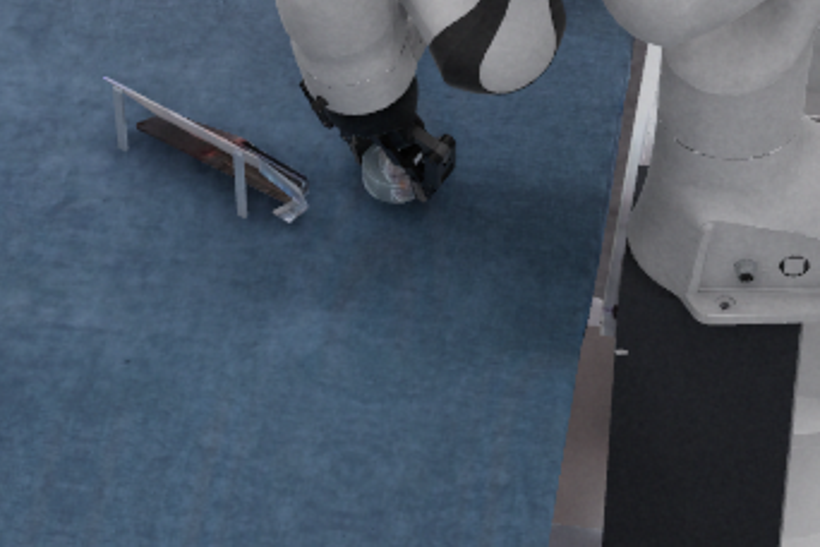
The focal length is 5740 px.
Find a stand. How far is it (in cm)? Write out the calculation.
Location: (233, 147)
Edges: (115, 106), (304, 212)
Size in pixels = √((304 − 115)² + (212 − 106)²) = 217 px
Physical size ≈ 17.0 cm
Depth = focal length × physical size ÷ size in pixels = 5740 × 17.0 ÷ 217 = 449.7 cm
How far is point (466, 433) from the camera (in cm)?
431.8
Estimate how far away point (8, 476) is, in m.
4.31
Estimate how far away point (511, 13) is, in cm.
416.8
